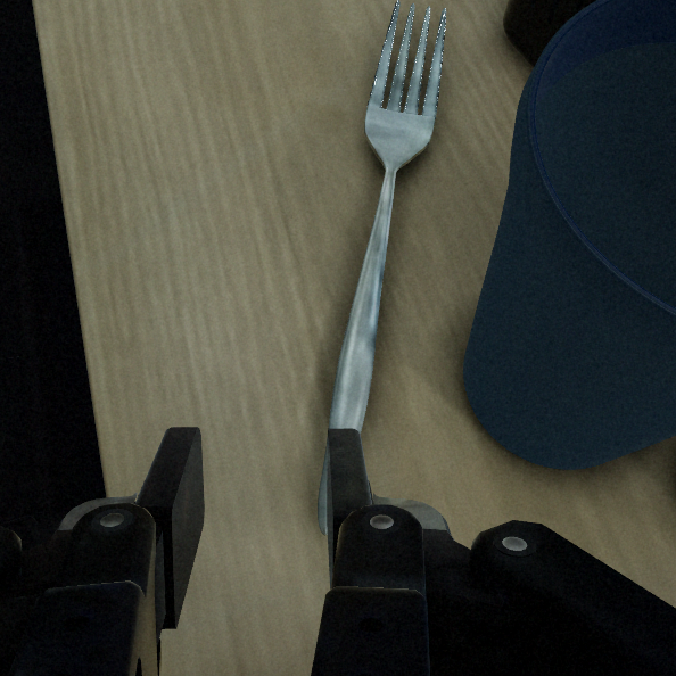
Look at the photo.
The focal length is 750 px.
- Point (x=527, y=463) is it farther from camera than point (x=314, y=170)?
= nope
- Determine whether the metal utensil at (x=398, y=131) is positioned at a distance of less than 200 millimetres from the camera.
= nope
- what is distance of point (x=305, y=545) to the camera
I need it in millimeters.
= 222
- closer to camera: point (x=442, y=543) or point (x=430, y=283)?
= point (x=442, y=543)
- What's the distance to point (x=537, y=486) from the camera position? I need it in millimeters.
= 233
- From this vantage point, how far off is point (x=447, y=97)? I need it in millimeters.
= 295
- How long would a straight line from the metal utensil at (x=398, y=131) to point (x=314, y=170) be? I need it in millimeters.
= 36
